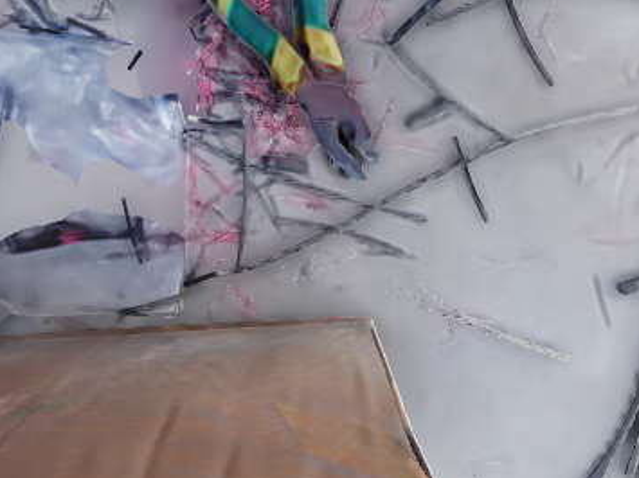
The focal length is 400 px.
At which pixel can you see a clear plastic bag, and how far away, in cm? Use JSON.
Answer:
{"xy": [35, 272], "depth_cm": 22.3}

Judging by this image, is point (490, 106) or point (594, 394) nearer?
point (490, 106)

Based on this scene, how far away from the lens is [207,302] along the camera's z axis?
0.836 ft

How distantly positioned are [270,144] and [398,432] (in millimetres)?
154

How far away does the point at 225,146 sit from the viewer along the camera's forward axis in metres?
0.232

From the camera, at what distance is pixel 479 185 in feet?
0.855

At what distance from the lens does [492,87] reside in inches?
9.71

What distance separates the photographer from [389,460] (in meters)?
0.157

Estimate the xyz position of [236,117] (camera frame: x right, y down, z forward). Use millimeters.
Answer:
(-56, -78, 229)

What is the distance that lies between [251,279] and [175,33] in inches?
6.23

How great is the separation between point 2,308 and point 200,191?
14.3cm

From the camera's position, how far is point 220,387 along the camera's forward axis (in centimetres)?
17.3

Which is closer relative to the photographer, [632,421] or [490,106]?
[490,106]

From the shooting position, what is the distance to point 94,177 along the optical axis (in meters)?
0.225

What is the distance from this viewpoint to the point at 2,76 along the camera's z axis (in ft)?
0.641

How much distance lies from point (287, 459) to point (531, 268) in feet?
0.647

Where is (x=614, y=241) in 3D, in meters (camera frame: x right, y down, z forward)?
(0.166, -0.007, 0.281)
